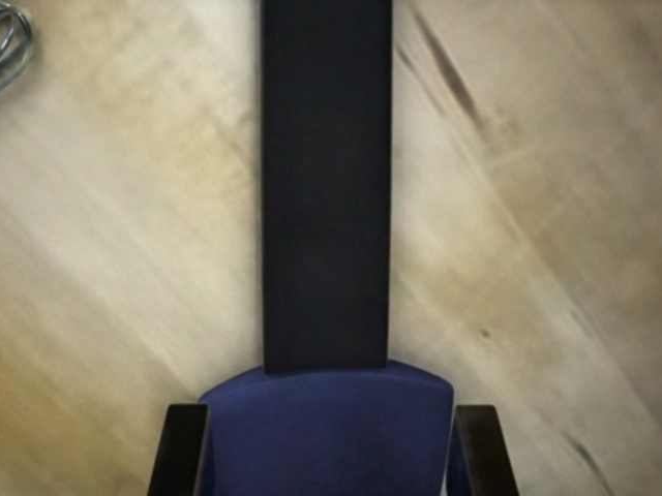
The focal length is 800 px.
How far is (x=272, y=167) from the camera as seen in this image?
0.593ft

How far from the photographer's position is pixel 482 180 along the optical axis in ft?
0.649

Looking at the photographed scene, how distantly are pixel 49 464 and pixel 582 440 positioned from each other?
15.7cm

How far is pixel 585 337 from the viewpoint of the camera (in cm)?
22.0

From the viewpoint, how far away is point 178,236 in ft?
0.662

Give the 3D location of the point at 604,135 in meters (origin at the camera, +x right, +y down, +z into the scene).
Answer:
(0.066, -0.027, 0.194)

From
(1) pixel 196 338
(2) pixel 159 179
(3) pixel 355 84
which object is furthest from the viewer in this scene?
(1) pixel 196 338

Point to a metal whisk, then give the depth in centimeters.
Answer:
(2, 5), 16.7 centimeters

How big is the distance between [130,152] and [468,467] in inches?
4.32

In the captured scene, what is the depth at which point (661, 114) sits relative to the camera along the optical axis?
19.2 cm

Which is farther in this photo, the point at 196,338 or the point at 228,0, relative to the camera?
the point at 196,338

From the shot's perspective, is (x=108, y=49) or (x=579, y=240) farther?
(x=579, y=240)

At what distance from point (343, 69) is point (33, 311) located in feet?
0.347

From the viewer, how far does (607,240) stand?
0.207 m

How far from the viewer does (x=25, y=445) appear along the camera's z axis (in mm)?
230

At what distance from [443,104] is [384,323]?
0.057 meters

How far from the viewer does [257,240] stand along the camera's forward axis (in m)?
0.203

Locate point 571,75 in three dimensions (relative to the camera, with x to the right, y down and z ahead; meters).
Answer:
(0.056, -0.040, 0.187)
